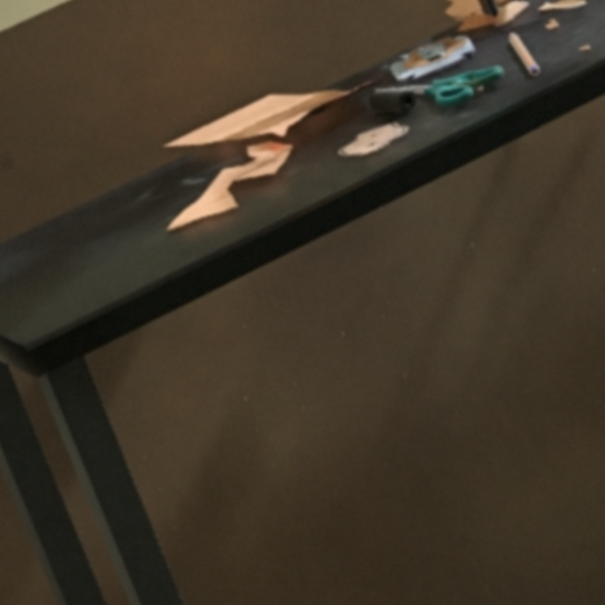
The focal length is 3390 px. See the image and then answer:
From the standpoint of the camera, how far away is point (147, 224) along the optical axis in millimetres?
2943

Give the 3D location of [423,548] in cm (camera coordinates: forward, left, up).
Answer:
(337.8, -12.0, -24.5)

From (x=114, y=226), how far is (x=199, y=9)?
316 mm

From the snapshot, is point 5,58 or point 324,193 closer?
point 324,193

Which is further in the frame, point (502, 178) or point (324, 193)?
point (502, 178)

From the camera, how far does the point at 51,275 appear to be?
9.508 ft

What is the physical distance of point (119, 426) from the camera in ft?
10.588

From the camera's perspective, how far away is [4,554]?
10.490ft

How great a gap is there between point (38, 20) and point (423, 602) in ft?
2.341

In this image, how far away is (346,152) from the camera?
292.0 cm

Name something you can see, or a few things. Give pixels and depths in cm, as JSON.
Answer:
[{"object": "small beige scrap", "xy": [387, 133], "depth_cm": 292.6}, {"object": "large tan sheet", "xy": [272, 109], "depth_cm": 315.2}, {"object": "large tan offcut", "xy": [212, 198], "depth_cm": 292.3}, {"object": "silvery metal plate", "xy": [398, 71], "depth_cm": 311.0}, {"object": "green handled scissors", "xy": [439, 91], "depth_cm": 297.1}]

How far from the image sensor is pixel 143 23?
10.441 ft

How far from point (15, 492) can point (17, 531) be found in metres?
0.131

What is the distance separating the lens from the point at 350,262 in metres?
3.303

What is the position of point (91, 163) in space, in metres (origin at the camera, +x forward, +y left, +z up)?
(3.180, 0.198, 0.130)

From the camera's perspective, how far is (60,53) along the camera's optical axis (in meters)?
3.153

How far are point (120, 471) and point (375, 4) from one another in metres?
0.660

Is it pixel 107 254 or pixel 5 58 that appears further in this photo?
pixel 5 58
